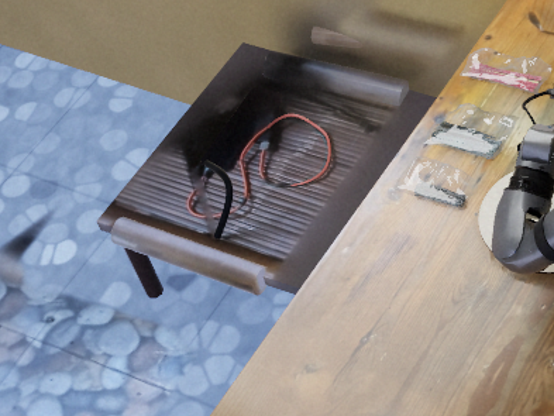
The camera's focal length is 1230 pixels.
The depth of pixel column 553, row 230 is 5.2 ft.
The vector from pixel column 158, row 279 to pixel column 512, row 198 has a length of 4.7 ft.
Pixel column 330, row 154 is more remote from the camera than pixel column 512, row 198 by 3.4 ft.
Between pixel column 158, row 279 and pixel column 516, row 217, the object deeper in the scene is pixel column 158, row 279.
